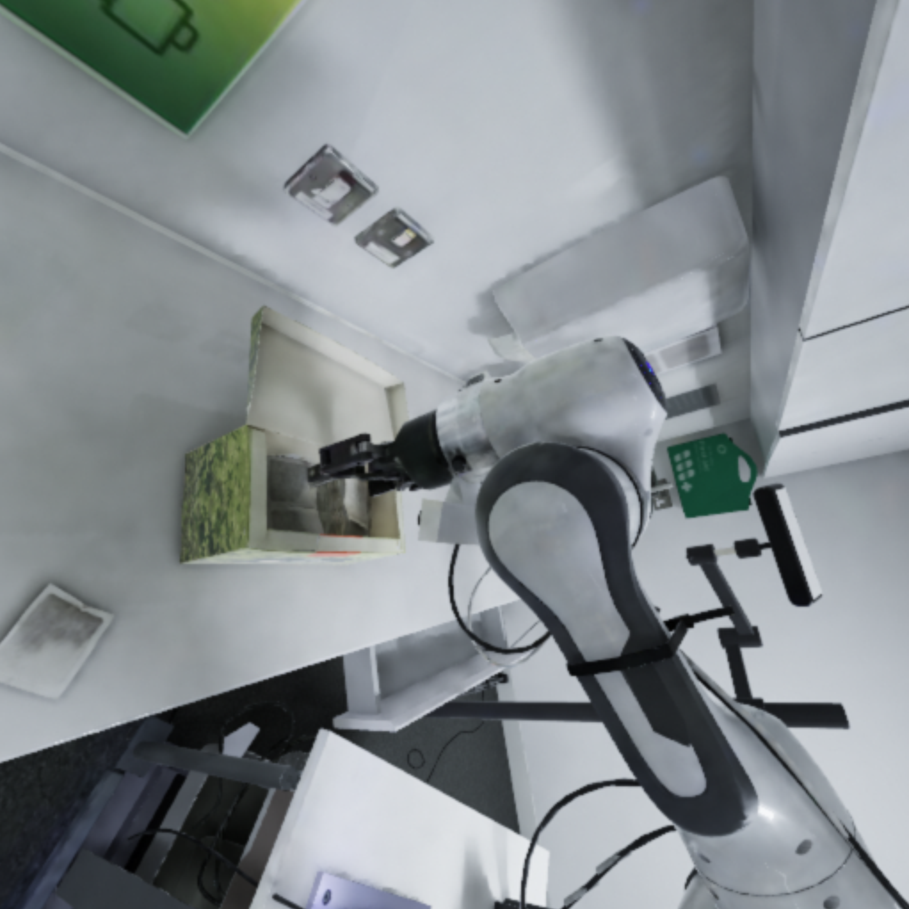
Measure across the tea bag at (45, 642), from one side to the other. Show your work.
Real span ≈ 6.4 cm
Edge pixels: (16, 622), (80, 666)
Span in pixels = √((80 - 16)² + (666 - 622)²) = 78 px
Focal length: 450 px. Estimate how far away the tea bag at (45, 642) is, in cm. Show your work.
Depth = focal length × real span / span in pixels = 450 × 6.4 / 78 = 36.9 cm
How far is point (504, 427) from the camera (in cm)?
37.3
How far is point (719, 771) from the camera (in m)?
0.257
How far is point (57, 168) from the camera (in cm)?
49.1
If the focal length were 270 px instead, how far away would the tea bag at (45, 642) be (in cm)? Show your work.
Depth = focal length × real span / span in pixels = 270 × 6.4 / 78 = 22.2 cm
